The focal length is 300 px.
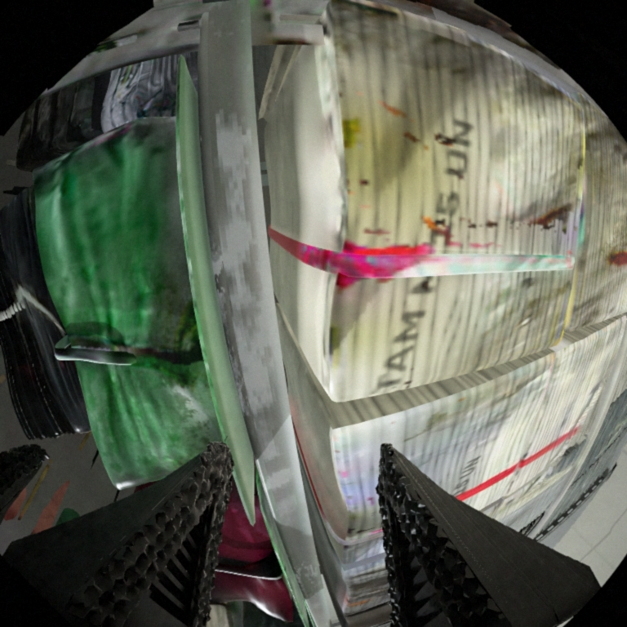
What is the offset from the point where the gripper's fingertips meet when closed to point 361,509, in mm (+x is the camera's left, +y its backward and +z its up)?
(-42, -112, -109)

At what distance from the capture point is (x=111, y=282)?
0.124 m

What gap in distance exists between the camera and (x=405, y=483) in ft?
0.210

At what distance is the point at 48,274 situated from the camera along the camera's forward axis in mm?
113

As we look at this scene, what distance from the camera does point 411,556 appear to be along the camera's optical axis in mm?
62

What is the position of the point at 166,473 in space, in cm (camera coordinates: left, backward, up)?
(8.7, -14.6, -9.5)

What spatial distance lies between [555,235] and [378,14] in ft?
0.597

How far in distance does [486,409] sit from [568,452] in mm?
318

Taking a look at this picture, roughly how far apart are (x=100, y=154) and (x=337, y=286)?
5.52 inches

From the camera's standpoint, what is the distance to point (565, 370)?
22.2 centimetres

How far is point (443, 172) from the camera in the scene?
128 millimetres

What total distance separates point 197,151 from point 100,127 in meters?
0.362

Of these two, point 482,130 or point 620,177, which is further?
point 620,177

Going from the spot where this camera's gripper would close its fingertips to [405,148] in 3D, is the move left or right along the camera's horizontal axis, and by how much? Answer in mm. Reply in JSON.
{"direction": "right", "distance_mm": 46}

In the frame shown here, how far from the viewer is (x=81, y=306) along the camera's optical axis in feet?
0.404

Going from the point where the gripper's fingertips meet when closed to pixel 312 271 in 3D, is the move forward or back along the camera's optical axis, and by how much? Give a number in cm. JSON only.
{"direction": "forward", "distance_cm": 7.2}

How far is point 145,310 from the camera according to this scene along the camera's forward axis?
5.14 inches

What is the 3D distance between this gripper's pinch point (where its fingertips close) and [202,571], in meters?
0.050

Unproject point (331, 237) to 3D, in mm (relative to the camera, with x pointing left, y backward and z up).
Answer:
(-9, -145, 37)

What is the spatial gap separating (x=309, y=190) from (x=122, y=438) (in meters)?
0.181

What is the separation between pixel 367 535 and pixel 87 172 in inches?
13.36

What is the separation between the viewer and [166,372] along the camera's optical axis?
0.136m

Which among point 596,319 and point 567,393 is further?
point 567,393

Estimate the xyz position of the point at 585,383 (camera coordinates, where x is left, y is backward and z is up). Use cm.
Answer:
(-33.4, -25.3, -8.6)

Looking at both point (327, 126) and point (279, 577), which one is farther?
point (279, 577)
